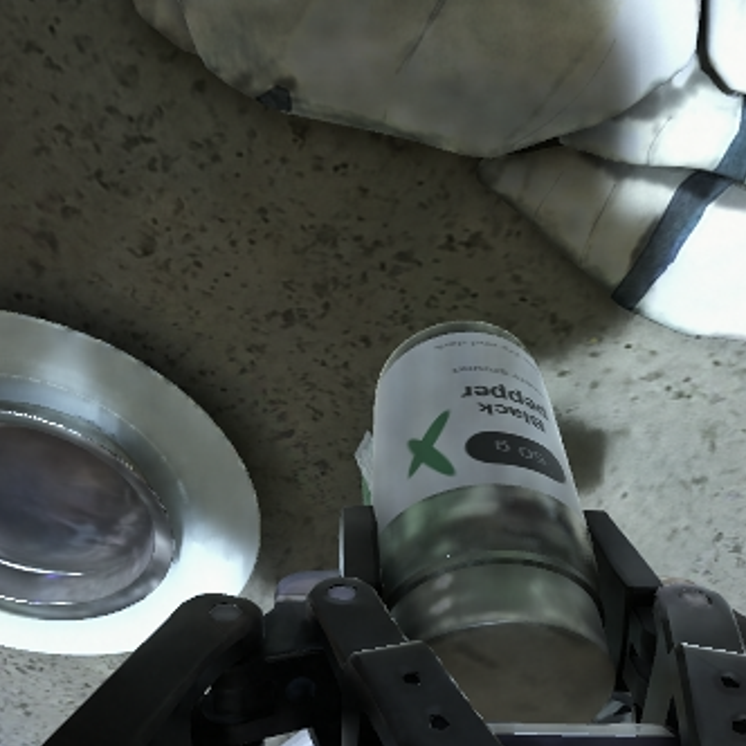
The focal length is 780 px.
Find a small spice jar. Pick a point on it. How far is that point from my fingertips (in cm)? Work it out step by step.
Where the fingertips would meet: pixel (466, 546), depth ~ 17.6 cm
Small spice jar: pixel (452, 475), depth ~ 14.9 cm
Ahead = object depth - fingertip depth = 14.9 - 17.6 = -2.7 cm
Right of the fingertips ~ -0.7 cm
Down from the fingertips ~ -1.6 cm
Straight-line distance = sqrt(ahead**2 + right**2 + down**2) = sqrt((-2.7)**2 + (-0.7)**2 + (-1.6)**2) = 3.2 cm
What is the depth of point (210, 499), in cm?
36.6
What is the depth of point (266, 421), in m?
0.36
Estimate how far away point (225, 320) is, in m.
0.32
